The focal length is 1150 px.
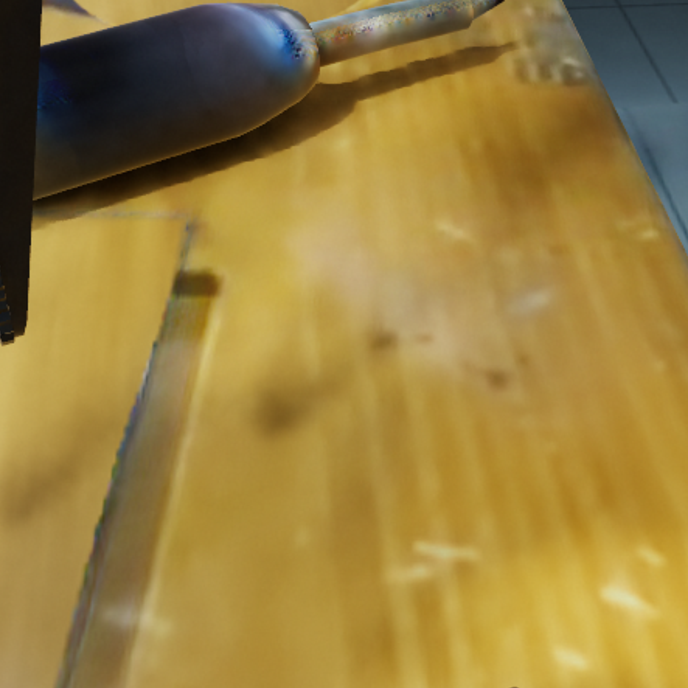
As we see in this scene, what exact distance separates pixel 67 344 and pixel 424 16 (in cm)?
8.7

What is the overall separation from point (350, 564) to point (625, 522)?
3.1cm

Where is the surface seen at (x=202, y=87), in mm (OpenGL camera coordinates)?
(-21, 38, -173)

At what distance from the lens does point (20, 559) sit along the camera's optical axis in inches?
4.87

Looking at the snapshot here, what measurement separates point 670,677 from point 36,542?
68mm

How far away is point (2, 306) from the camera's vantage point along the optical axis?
0.085m

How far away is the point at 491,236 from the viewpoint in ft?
0.552

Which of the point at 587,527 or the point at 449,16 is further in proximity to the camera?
the point at 449,16

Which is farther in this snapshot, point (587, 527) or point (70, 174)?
point (70, 174)

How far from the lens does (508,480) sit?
0.132 m

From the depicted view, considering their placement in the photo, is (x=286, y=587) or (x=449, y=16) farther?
(x=449, y=16)

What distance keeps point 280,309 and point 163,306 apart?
1.6cm

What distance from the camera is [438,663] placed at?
11.4 centimetres

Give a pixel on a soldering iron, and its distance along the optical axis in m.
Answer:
(107, 111), 0.167 m

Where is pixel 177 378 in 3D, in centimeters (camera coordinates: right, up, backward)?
(-2.1, -0.4, -14.5)

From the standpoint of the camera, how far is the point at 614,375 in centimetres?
14.6

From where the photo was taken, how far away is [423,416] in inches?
5.52

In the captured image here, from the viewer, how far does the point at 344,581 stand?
0.399 feet
